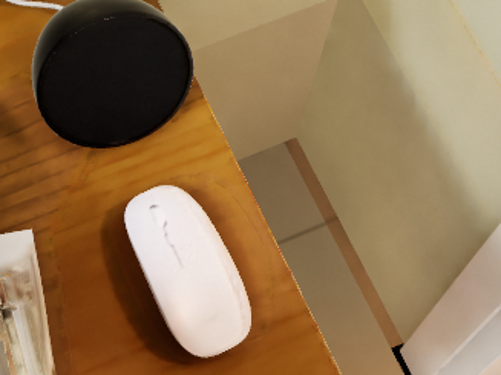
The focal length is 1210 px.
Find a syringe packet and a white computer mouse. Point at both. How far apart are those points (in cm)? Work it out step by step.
Syringe packet: pixel (14, 305), depth ≈ 73.4 cm
White computer mouse: pixel (184, 276), depth ≈ 73.9 cm
Difference in the image plane ≈ 10.4 cm
Depth difference = 73.9 - 73.4 = 0.5 cm
Straight-line distance = √(difference in the image plane² + depth difference²) = √(10.4² + 0.5²) = 10.4 cm
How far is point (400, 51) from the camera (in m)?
1.320
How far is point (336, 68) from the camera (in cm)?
152.5
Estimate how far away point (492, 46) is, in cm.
112.1
